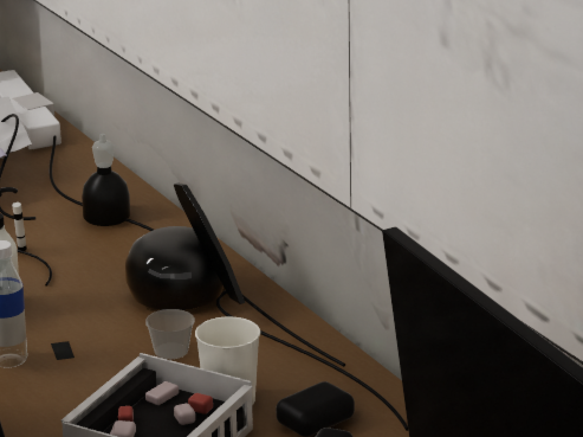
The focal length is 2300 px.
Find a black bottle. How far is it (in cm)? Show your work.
Position in the image: (99, 198)
Edges: (105, 137), (105, 225)
Apparent size = 225 - 137 = 88 px
True size ~ 14.8 cm
Depth = focal length * true size / apparent size = 2300 * 14.8 / 88 = 386.8 cm
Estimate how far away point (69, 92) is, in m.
4.285
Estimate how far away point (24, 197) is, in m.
3.958
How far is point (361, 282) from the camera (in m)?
3.433
